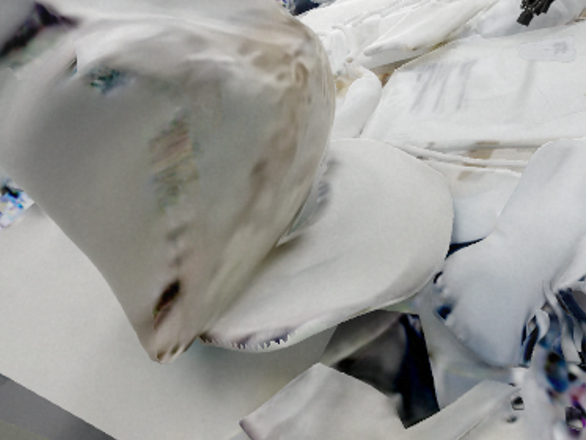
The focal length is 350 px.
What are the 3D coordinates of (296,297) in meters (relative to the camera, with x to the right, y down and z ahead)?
(0.004, 0.069, 0.311)

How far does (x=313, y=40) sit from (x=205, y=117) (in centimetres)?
14.4

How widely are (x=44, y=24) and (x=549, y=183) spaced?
1.572 ft

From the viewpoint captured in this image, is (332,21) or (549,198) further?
(332,21)

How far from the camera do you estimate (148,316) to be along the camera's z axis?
1.062ft

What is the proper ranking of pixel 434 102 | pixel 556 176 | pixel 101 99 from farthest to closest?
pixel 434 102 > pixel 556 176 > pixel 101 99

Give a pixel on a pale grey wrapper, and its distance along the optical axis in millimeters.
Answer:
(354, 415), 277 millimeters

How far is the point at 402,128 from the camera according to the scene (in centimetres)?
56.6

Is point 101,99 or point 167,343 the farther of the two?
point 167,343

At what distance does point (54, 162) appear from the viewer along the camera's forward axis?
0.30 metres

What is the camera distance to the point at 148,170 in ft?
0.95

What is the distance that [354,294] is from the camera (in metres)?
0.29

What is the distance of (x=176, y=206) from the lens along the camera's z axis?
0.973 ft

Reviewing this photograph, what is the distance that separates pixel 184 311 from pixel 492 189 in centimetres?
37.1

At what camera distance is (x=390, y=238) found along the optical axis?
0.34 metres

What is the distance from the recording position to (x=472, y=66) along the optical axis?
0.66 m

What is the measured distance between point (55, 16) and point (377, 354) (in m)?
0.38

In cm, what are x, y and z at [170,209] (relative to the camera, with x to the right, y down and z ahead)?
(-9.9, -0.8, 29.7)
